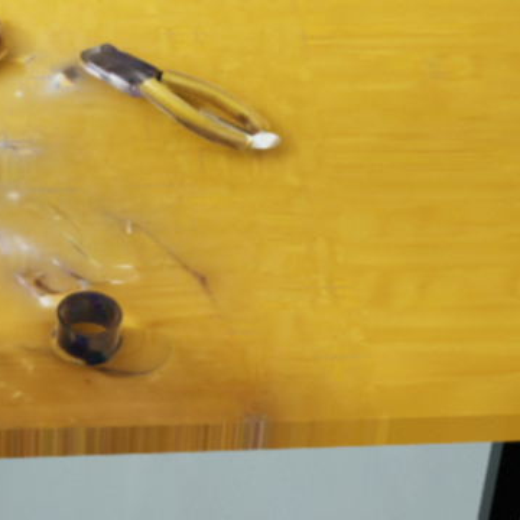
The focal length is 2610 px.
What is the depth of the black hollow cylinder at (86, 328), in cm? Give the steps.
Physical span ≈ 3.6 cm
Edge pixels: (86, 290), (86, 365)
Span in the image = 365 - 290 = 75 px
Depth = focal length * physical span / span in the image = 2610 * 3.6 / 75 = 125.3 cm
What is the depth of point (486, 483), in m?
2.108
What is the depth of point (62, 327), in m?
1.216
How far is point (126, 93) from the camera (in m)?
1.374
